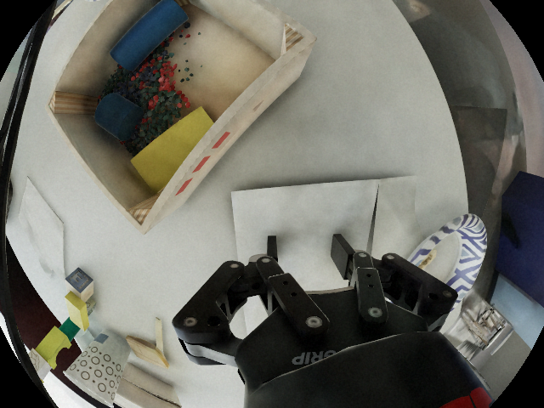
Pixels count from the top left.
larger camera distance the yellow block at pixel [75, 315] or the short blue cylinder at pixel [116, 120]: the yellow block
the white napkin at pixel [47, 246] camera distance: 16.6 cm
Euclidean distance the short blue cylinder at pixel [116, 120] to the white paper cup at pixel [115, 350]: 31.6 cm
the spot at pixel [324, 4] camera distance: 10.9 cm
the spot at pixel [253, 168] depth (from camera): 14.9 cm
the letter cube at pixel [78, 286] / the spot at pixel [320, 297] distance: 27.5 cm
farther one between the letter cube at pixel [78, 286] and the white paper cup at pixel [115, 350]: the white paper cup
